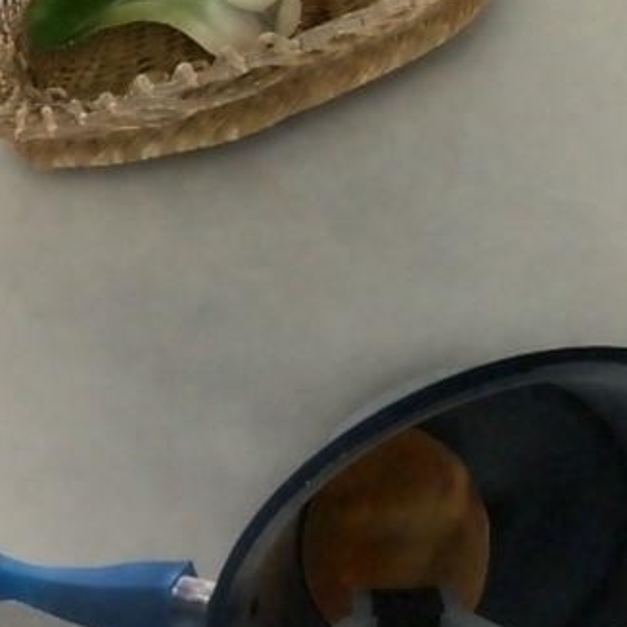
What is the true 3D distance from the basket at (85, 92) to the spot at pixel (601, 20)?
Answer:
27.9 cm
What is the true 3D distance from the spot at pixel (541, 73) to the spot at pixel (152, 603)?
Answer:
25.8 cm
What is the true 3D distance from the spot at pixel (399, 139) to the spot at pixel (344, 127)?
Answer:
2.5 cm
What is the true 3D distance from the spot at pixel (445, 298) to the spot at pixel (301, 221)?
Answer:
6.6 cm
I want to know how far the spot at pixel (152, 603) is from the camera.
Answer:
9.9 cm
